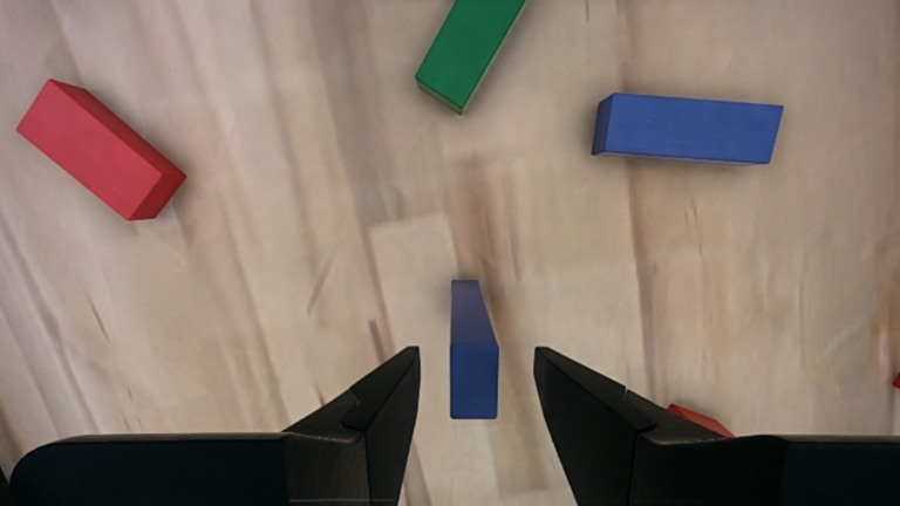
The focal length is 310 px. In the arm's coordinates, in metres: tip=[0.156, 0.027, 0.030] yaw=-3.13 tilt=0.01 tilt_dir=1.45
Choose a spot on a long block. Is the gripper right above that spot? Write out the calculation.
Long block: at (752, 127)
Going straight down, the gripper lands at: (467, 301)
Error right in the picture ≈ 0.126 m
Error up in the picture ≈ 0.086 m
Picture right, in the arm's axes = (cos(yaw), sin(yaw)) = (cos(-3.13), sin(-3.13)) = (-1.000, -0.012)
Picture up, in the arm's axes = (-sin(yaw), cos(yaw)) = (0.012, -1.000)
Move = error right × picture right + error up × picture up = 0.126 × (-1.000, -0.012) + 0.086 × (0.012, -1.000) = (-0.125, -0.088) m
New position = tip + move = (0.156, 0.027) + (-0.125, -0.088) = (0.031, -0.061) m
Length of the move = √((-0.125)² + (-0.088)²) = 0.153 m
Lined up (within 0.02 m)? 0.153 ≥ 0.02, so no
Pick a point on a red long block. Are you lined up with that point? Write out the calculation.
Red long block: at (75, 123)
Going straight down, the gripper lands at: (467, 301)
Error right in the picture ≈ -0.176 m
Error up in the picture ≈ 0.090 m
Picture right, in the arm's axes = (cos(yaw), sin(yaw)) = (cos(-3.13), sin(-3.13)) = (-1.000, -0.012)
Picture up, in the arm's axes = (-sin(yaw), cos(yaw)) = (0.012, -1.000)
Move = error right × picture right + error up × picture up = -0.176 × (-1.000, -0.012) + 0.090 × (0.012, -1.000) = (0.177, -0.088) m
New position = tip + move = (0.156, 0.027) + (0.177, -0.088) = (0.333, -0.061) m
Length of the move = √(0.177² + (-0.088)²) = 0.198 m
Lined up (within 0.02 m)? 0.198 ≥ 0.02, so no
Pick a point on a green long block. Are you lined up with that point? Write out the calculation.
Green long block: at (477, 48)
Going straight down, the gripper lands at: (467, 301)
Error right in the picture ≈ 0.003 m
Error up in the picture ≈ 0.118 m
Picture right, in the arm's axes = (cos(yaw), sin(yaw)) = (cos(-3.13), sin(-3.13)) = (-1.000, -0.012)
Picture up, in the arm's axes = (-sin(yaw), cos(yaw)) = (0.012, -1.000)
Move = error right × picture right + error up × picture up = 0.003 × (-1.000, -0.012) + 0.118 × (0.012, -1.000) = (-0.002, -0.118) m
New position = tip + move = (0.156, 0.027) + (-0.002, -0.118) = (0.154, -0.091) m
Length of the move = √((-0.002)² + (-0.118)²) = 0.118 m
Lined up (within 0.02 m)? 0.118 ≥ 0.02, so no
